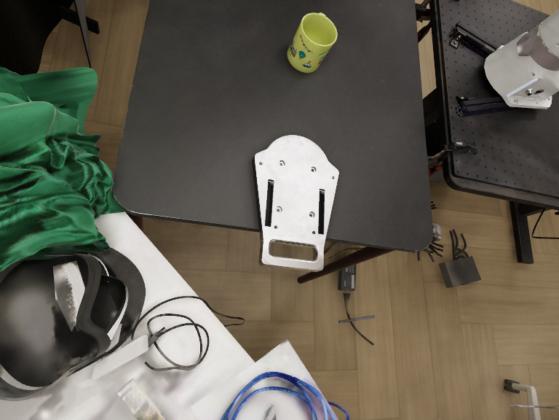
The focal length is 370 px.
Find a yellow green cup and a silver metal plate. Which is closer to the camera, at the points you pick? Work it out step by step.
Yellow green cup: pixel (321, 35), depth ≈ 85.5 cm
Silver metal plate: pixel (297, 223), depth ≈ 73.5 cm
Compare the depths: 73.5 < 85.5
Closer to the camera: silver metal plate
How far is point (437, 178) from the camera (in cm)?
183.9
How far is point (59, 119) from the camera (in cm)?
60.0
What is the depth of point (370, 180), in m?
0.845
